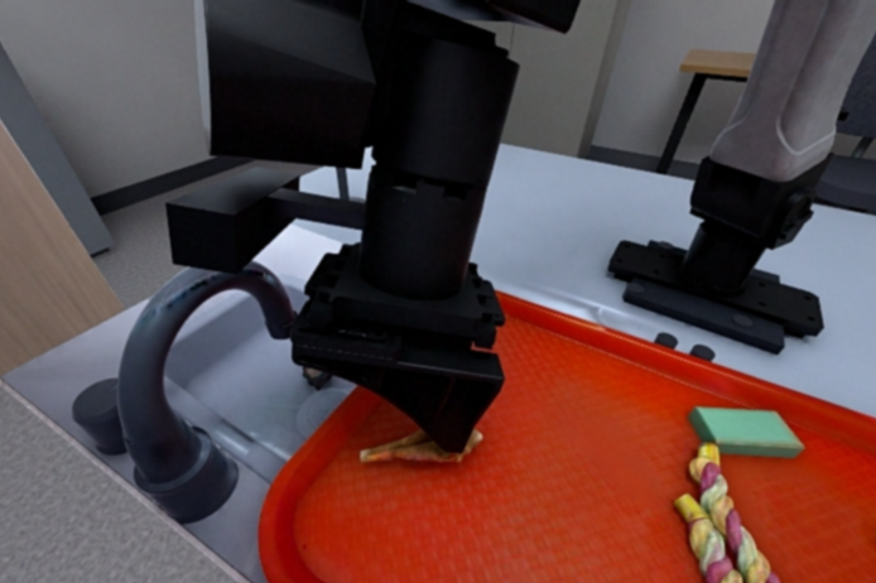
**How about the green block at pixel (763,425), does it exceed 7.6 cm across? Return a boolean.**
false

